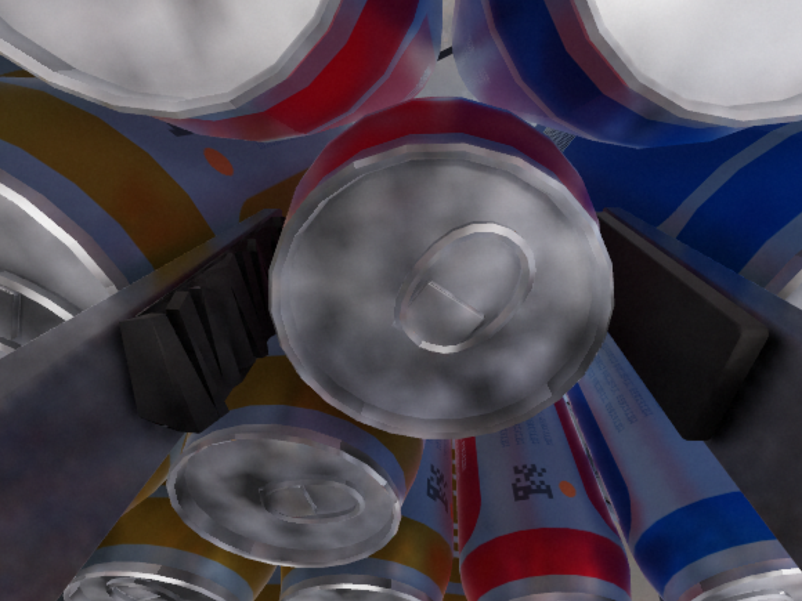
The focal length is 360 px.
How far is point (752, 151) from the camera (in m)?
0.062
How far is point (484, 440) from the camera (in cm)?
16.2
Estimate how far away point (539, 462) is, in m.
0.144
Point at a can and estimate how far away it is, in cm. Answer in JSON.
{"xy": [505, 265], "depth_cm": 5.6}
